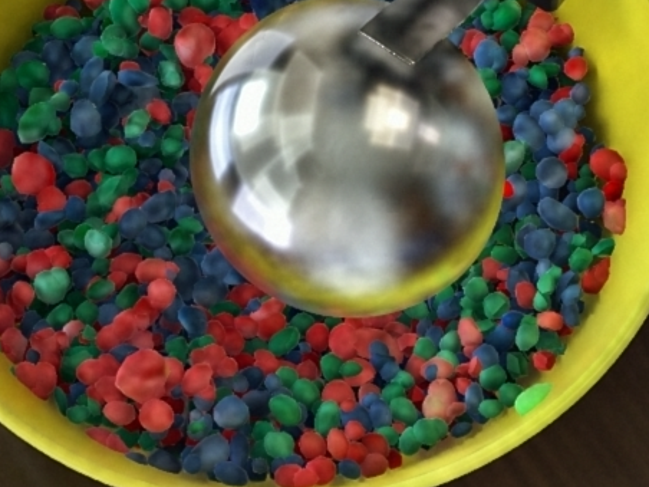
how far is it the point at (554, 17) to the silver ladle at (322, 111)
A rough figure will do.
Approximately 12 centimeters.

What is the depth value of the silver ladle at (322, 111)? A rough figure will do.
45 centimeters or so.

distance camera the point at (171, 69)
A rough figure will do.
Maybe 55 centimeters.

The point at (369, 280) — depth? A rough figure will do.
Roughly 46 centimeters from the viewpoint.

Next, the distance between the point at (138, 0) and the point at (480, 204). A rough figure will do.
I get 12 centimeters.

